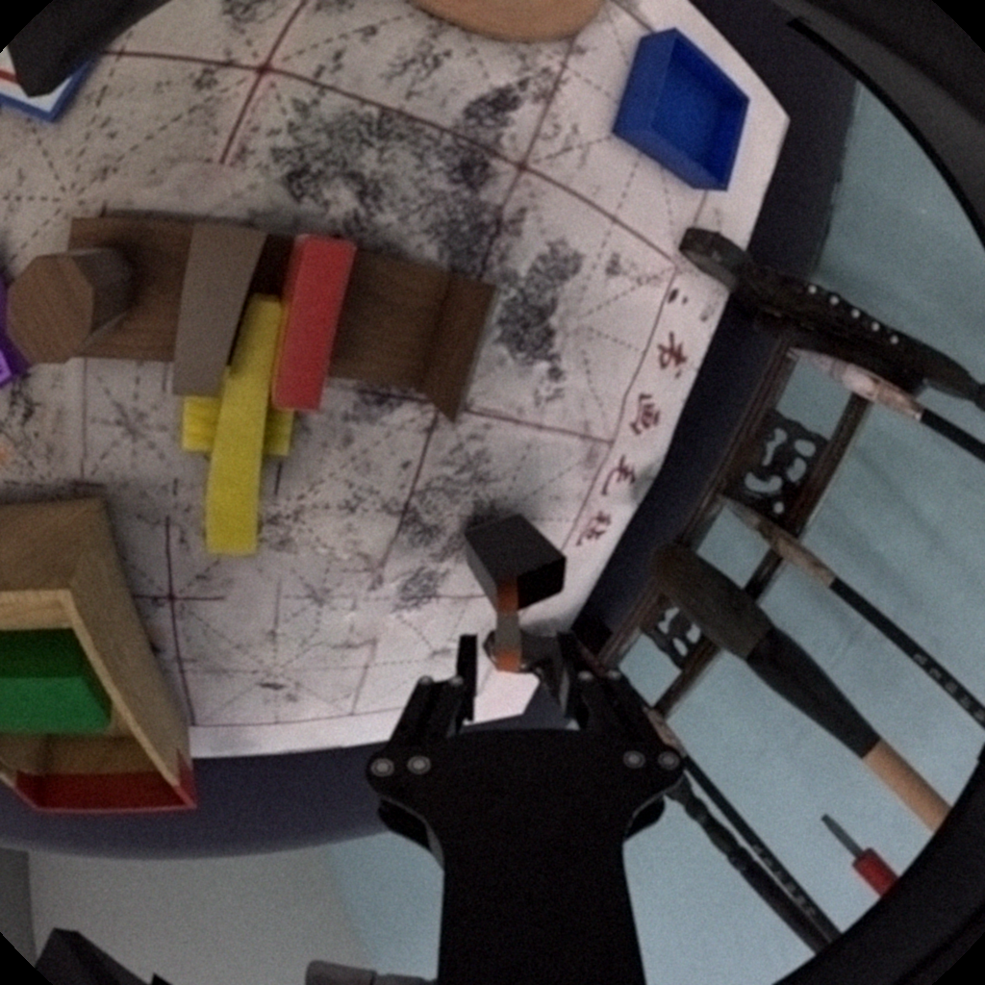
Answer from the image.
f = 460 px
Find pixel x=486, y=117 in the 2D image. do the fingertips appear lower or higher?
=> In the 2D image, the fingertips appear lower than pixel x=486, y=117.
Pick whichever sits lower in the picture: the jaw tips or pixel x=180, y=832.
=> In the picture, pixel x=180, y=832 appears lower than the jaw tips.
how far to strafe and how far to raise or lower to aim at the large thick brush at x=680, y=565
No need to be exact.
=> The move is 8 cm right and 2 cm up.
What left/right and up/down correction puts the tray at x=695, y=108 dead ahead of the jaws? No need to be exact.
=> Correction is 9 cm right and 24 cm up.
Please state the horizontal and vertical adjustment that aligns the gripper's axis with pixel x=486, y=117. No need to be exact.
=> You'd go 1 cm left and 20 cm up.
